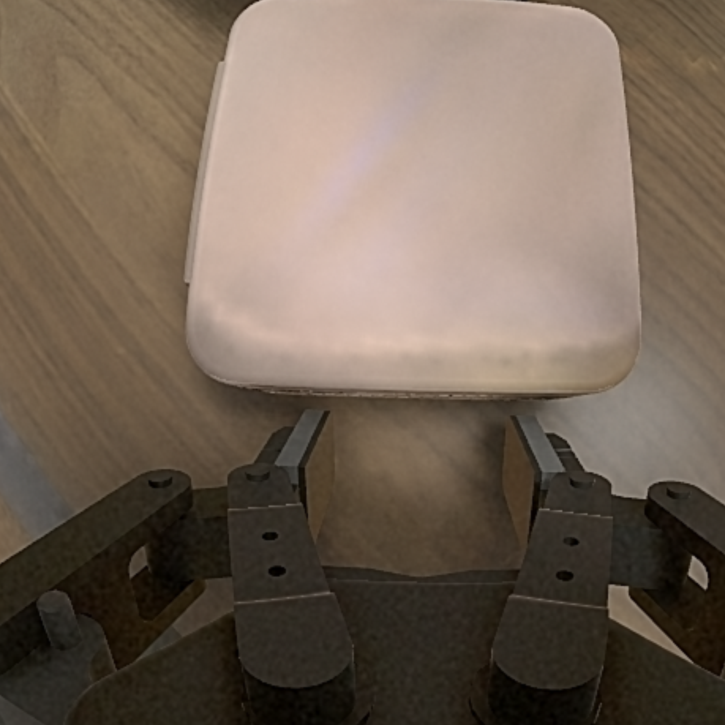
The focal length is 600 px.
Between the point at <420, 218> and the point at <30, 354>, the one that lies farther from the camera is the point at <30, 354>.
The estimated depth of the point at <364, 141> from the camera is 12.3 cm.
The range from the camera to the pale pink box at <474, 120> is 12.2 cm.
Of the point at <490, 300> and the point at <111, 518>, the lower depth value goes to the point at <111, 518>.
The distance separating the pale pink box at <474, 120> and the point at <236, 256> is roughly 5.9 cm.
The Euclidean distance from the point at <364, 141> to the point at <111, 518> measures 9.0 cm.
